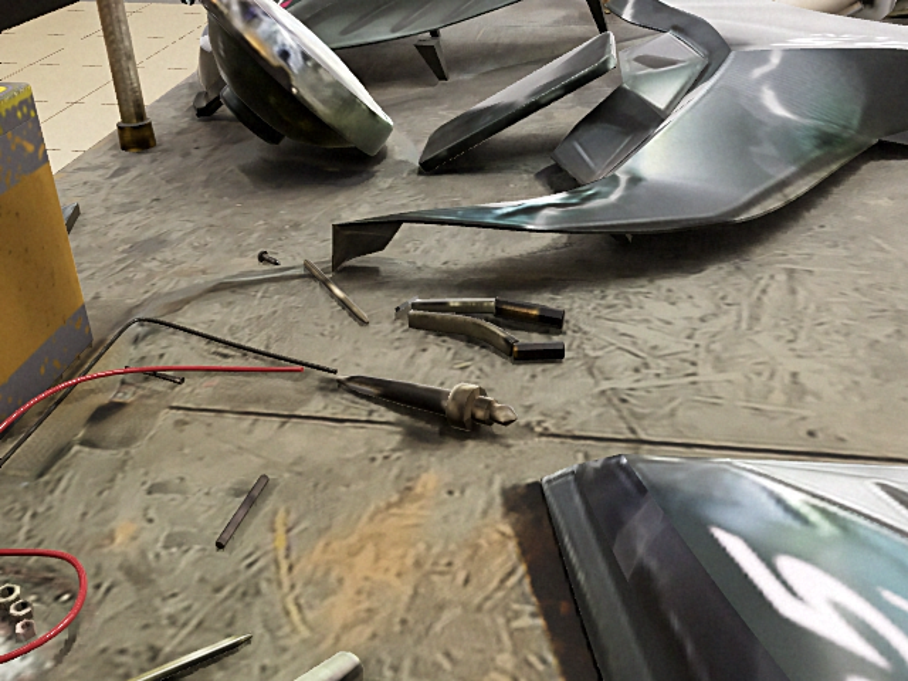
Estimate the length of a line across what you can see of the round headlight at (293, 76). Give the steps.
Physical size ≈ 7.8 cm
Endpoints: (287, 137), (300, 22)
Apparent size = √((300 − 287)² + (137 − 22)²) = 116 px
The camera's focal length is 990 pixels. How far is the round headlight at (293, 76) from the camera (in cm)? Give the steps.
Depth = focal length × physical size / apparent size = 990 × 7.8 / 116 = 66.6 cm
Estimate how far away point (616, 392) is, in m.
0.45
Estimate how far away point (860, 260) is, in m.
0.56
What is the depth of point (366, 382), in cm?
45.1
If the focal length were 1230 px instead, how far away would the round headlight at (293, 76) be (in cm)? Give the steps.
Depth = focal length × physical size / apparent size = 1230 × 7.8 / 116 = 82.7 cm
